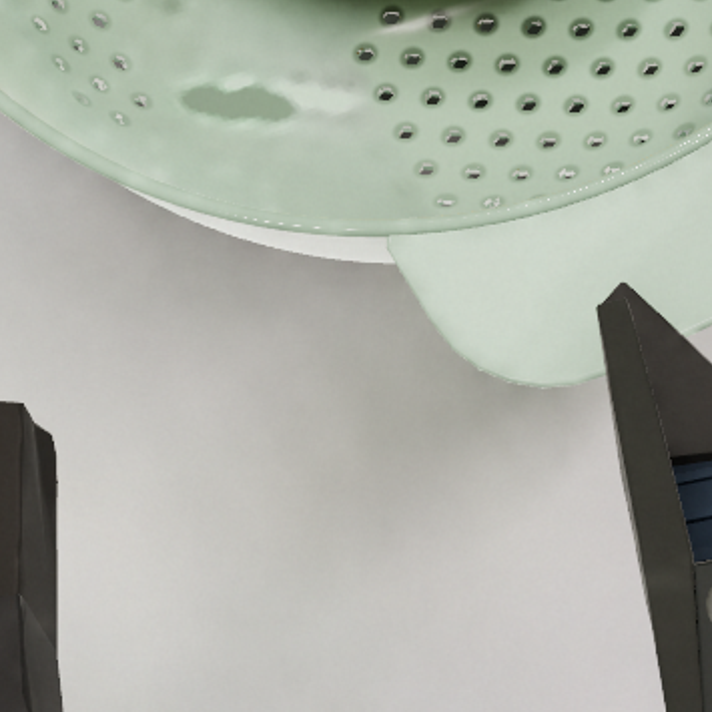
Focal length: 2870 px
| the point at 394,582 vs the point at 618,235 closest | The point at 618,235 |
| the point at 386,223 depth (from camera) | 40 cm |
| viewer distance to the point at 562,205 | 40 cm |
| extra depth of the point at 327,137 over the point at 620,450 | 18 cm |
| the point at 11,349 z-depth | 50 cm |
